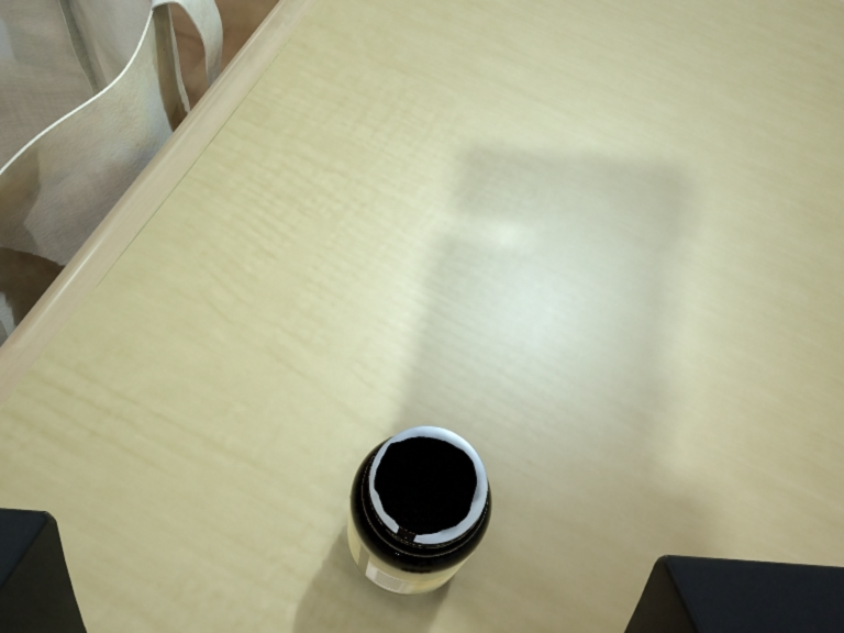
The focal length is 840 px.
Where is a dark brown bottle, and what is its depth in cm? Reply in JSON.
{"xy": [413, 526], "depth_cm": 33.0}
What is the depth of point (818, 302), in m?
0.397
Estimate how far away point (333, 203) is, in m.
0.394
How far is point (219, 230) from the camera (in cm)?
38.3
